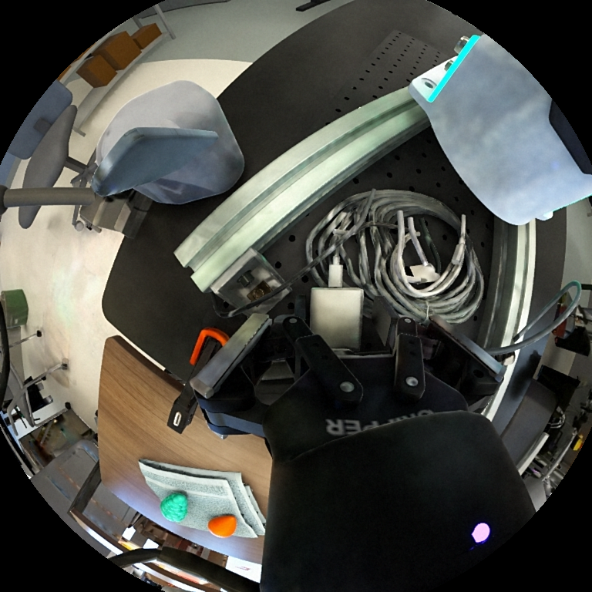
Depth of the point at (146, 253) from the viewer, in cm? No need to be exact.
Close to 20 centimetres.
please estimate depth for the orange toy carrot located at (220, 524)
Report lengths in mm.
187 millimetres.
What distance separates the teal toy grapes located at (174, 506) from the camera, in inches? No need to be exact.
Somewhere near 7 inches.
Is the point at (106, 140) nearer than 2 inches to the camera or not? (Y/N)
N
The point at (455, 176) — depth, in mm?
Somewhere near 173 millimetres.
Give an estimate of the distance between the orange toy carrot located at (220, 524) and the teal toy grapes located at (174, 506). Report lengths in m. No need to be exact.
Straight line: 0.07 metres.
